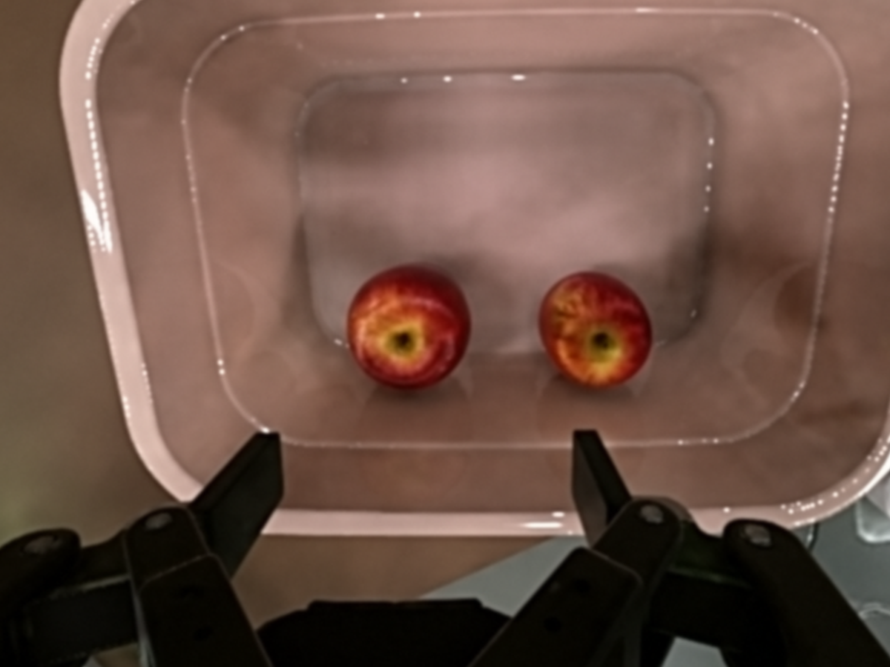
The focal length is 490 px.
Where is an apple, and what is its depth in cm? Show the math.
Location: (396, 339)
Edge pixels: (408, 262), (408, 391)
Apparent size = 391 − 262 = 129 px
Real size ≈ 7.6 cm
Depth = focal length × real size ÷ apparent size = 490 × 7.6 ÷ 129 = 28.9 cm
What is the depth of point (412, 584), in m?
0.399
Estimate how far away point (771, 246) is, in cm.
26.4
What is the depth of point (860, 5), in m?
0.183
